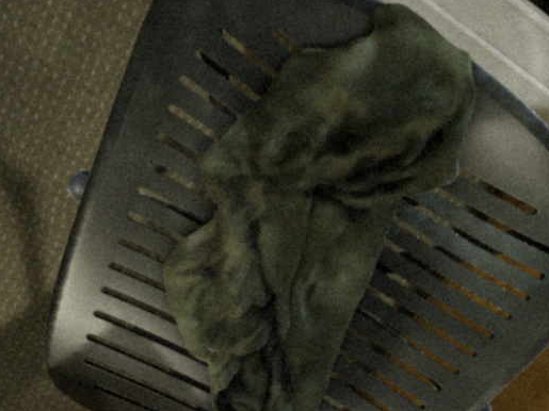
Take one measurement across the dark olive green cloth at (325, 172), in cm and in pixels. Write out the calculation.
Actual size: about 38.1 cm
Edge pixels: (211, 394), (410, 9)
Size in pixels = sqrt((410 - 211)^2 + (394 - 9)^2) = 433 px
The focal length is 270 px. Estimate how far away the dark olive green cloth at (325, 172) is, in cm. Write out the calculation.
Distance = focal length * actual size / size in pixels = 270 * 38.1 / 433 = 23.8 cm
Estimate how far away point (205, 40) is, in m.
0.232
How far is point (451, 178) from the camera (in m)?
0.241
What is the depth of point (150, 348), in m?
0.285
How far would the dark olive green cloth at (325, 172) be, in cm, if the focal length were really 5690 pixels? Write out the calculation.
Distance = focal length * actual size / size in pixels = 5690 * 38.1 / 433 = 500.7 cm
